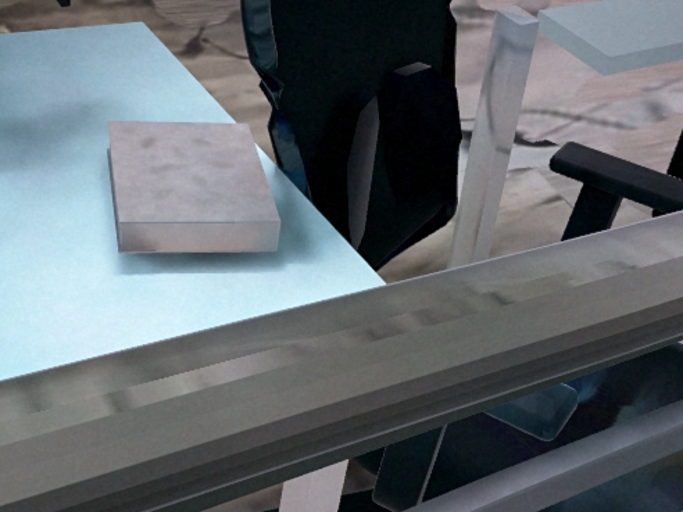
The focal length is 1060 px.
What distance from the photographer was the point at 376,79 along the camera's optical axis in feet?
4.799

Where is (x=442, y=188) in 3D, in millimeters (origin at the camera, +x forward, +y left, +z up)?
(1702, -161, 109)

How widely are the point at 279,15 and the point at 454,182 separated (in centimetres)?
54.2

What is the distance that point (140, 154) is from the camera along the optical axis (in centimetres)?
120.1

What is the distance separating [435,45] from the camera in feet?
5.219

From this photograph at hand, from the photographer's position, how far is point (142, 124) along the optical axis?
126.0 centimetres

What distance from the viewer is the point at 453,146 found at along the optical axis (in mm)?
1603

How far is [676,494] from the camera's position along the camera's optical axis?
4.516ft

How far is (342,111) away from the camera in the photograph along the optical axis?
4.593 feet

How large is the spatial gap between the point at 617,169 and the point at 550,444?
45.5cm

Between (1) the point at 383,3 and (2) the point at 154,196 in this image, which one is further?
(1) the point at 383,3

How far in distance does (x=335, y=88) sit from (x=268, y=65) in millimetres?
172

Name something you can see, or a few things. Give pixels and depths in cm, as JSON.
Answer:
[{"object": "pale rectangular block", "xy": [176, 163], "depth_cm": 119.8}]

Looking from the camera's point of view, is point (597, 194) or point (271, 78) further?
point (597, 194)

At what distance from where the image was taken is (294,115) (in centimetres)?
130.9

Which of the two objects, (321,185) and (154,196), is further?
(321,185)

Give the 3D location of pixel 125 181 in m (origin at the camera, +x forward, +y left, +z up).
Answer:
(1.150, 0.235, 0.081)

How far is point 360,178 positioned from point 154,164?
0.308 meters
